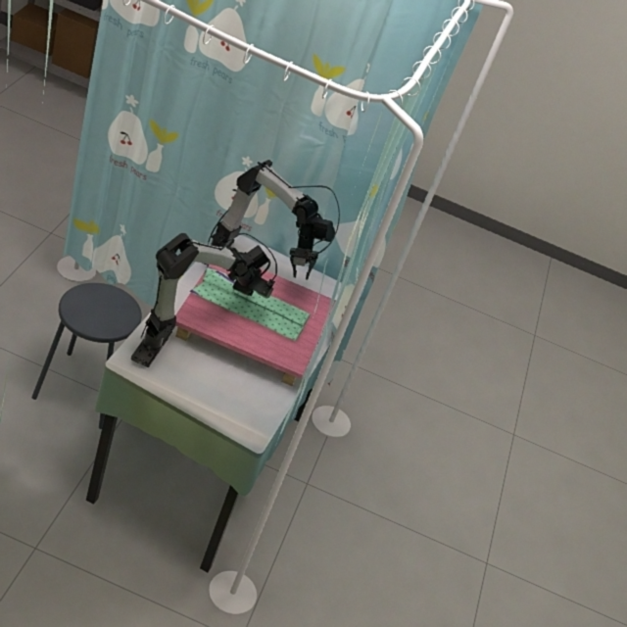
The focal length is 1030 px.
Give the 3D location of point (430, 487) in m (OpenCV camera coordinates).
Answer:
(0.503, 0.747, 4.416)

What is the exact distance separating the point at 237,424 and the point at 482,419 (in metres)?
1.808

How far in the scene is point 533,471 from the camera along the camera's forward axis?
4.667m

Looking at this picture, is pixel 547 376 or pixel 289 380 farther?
pixel 547 376

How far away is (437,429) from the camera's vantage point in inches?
184.74

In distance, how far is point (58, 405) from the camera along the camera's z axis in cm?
417.0

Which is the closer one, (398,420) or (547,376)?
(398,420)

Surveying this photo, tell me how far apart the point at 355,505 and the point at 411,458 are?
16.30 inches

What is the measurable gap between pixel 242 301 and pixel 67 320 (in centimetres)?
71.4

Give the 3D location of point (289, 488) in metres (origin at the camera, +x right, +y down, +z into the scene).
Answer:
(-0.098, 0.713, 4.192)

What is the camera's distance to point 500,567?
4197 mm

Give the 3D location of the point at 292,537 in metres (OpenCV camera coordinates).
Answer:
(-0.082, 0.874, 4.014)

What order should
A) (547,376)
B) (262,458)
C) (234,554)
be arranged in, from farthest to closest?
(547,376)
(234,554)
(262,458)

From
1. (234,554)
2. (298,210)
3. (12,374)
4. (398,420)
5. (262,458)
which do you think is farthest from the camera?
(398,420)

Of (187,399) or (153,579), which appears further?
(153,579)

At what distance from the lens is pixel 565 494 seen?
4.619 m

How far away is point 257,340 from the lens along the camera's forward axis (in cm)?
355.1

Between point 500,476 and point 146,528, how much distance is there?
64.29 inches

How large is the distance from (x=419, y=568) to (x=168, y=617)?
104.3 cm

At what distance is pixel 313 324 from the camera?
145.51 inches

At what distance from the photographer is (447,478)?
4.483 m

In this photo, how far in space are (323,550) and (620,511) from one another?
58.37 inches

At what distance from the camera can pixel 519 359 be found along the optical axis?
524.6 cm
